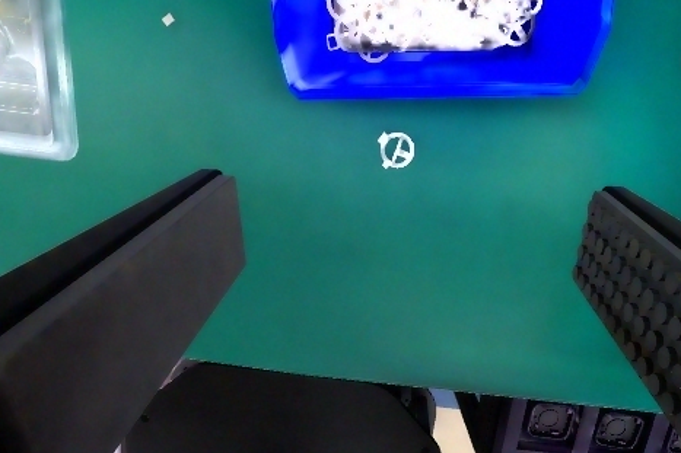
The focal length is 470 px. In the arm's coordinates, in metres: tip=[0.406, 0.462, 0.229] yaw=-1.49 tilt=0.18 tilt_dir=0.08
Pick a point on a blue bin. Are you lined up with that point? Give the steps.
Blue bin: at (565, 48)
Spot straight below the gripper: (405, 172)
Gap right in the image ≈ 0.060 m
Gap up in the image ≈ 0.053 m
Image right, in the arm's axes = (cos(yaw), sin(yaw)) = (cos(-1.49), sin(-1.49)) = (0.081, -0.997)
Image up, in the arm's axes = (-sin(yaw), cos(yaw)) = (0.997, 0.081)
Move = gap right × image right + gap up × image up = 0.060 × (0.081, -0.997) + 0.053 × (0.997, 0.081) = (0.058, -0.056) m
Target = tip + move = (0.406, 0.462) + (0.058, -0.056) = (0.464, 0.406) m
Distance to move = √(0.058² + (-0.056)²) = 0.081 m
Lined up (within 0.02 m)? 0.081 ≥ 0.02, so no
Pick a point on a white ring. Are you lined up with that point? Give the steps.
White ring: at (407, 156)
Spot straight below the gripper: (405, 172)
Gap right in the image ≈ 0.001 m
Gap up in the image ≈ 0.008 m
Image right, in the arm's axes = (cos(yaw), sin(yaw)) = (cos(-1.49), sin(-1.49)) = (0.081, -0.997)
Image up, in the arm's axes = (-sin(yaw), cos(yaw)) = (0.997, 0.081)
Move = gap right × image right + gap up × image up = 0.001 × (0.081, -0.997) + 0.008 × (0.997, 0.081) = (0.008, 0.000) m
Target = tip + move = (0.406, 0.462) + (0.008, 0.000) = (0.414, 0.462) m
Distance to move = √(0.008² + 0.000²) = 0.008 m
Lined up (within 0.02 m)? 0.008 < 0.02, so yes
